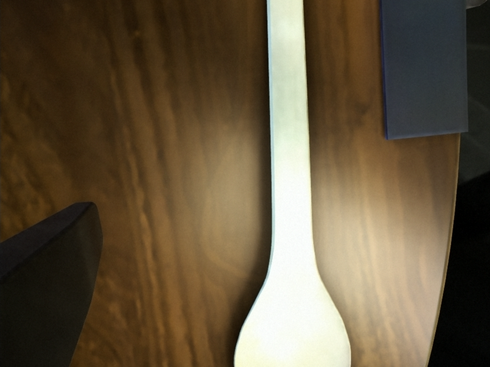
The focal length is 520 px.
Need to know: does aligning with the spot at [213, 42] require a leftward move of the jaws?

Yes.

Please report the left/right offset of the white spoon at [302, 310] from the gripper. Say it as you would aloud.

Right by six millimetres.

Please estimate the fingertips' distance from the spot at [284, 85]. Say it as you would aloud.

Fifty millimetres.

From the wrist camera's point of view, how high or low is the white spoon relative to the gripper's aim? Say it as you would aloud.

Down by fifty-four millimetres.

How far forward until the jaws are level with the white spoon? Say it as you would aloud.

Thirty-two millimetres.

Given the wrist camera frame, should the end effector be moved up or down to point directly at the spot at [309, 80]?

Up.

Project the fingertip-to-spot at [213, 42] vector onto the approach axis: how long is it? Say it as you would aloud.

Fifty-eight millimetres.

